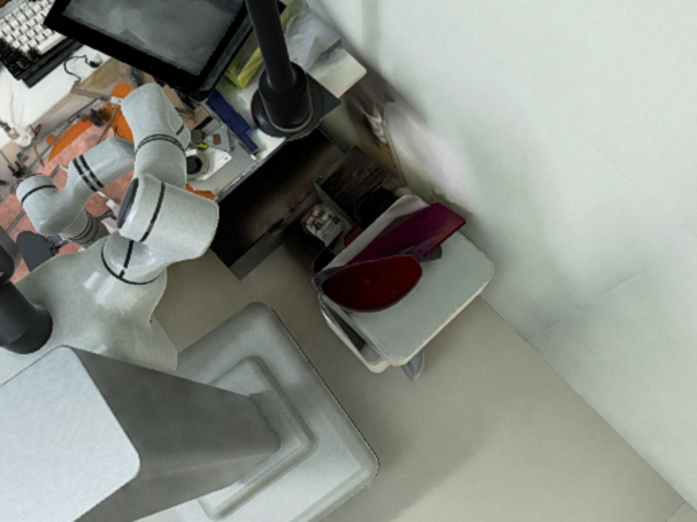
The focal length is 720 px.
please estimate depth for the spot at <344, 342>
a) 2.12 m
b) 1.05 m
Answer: a)
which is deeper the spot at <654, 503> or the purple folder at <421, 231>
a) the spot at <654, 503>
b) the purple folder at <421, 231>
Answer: a)
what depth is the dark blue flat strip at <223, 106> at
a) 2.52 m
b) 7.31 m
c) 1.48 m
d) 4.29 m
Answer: c)
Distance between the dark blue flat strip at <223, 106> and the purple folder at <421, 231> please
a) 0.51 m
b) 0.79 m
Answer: a)
